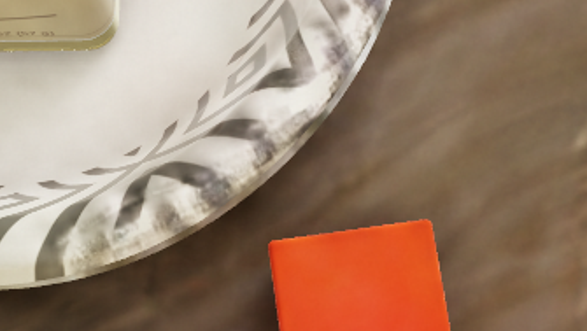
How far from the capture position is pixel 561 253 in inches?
9.45

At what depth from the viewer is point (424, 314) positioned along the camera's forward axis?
20.8cm

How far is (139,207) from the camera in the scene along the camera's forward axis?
0.661ft

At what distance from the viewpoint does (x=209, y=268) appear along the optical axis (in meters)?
0.241

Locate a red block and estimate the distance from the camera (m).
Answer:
(388, 319), 0.208 m

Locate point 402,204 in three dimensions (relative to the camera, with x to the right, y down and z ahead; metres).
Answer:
(0.022, 0.008, 0.244)

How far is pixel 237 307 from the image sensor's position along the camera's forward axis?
239mm

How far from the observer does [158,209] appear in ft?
0.660

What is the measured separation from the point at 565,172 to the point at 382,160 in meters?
0.036

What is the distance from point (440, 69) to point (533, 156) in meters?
0.026

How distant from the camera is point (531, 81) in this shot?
250mm

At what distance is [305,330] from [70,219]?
4.3 cm

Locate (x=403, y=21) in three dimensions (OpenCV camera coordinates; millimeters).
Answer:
(23, -30, 255)

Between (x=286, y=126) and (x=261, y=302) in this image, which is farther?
(x=261, y=302)

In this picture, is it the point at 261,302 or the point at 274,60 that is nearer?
the point at 274,60

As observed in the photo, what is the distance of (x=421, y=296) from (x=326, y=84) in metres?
0.039

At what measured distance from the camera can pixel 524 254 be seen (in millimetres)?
240
